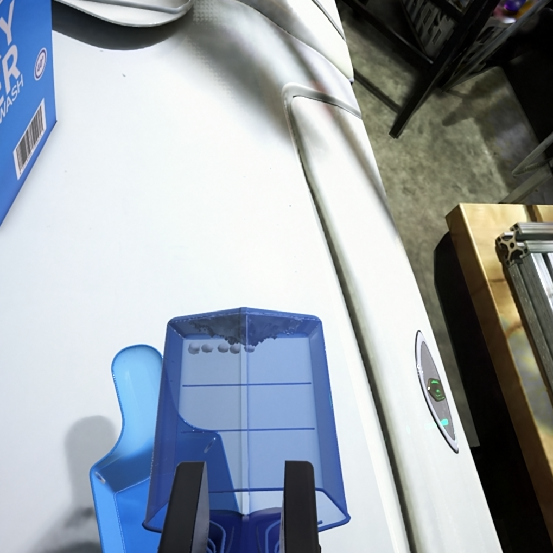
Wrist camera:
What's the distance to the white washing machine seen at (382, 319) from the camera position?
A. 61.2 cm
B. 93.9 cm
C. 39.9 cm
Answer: C.
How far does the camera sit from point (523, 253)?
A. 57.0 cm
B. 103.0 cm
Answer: A.
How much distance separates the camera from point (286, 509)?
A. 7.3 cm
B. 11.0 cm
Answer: B.
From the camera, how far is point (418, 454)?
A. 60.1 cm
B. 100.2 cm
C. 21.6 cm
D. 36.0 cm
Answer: D.
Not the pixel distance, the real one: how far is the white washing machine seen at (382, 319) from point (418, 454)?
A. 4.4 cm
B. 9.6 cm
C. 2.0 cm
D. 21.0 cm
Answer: B.
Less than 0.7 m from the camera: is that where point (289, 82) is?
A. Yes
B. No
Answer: A.
